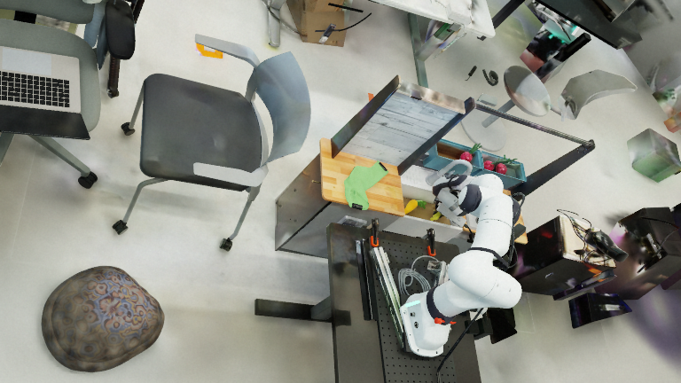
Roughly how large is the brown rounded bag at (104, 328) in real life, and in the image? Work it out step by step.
Physical size ≈ 37.9 cm
Endpoints: (73, 275), (125, 362)
Size in pixels = √((125 − 73)² + (362 − 275)²) = 101 px
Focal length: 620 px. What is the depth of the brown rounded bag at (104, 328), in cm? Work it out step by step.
Distance = focal length × physical size / size in pixels = 620 × 37.9 / 101 = 232.7 cm
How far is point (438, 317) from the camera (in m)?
2.05
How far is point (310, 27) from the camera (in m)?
3.68
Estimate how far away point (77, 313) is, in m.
2.24
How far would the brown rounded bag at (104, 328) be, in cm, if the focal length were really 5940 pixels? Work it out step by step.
Distance = focal length × physical size / size in pixels = 5940 × 37.9 / 101 = 2229.0 cm
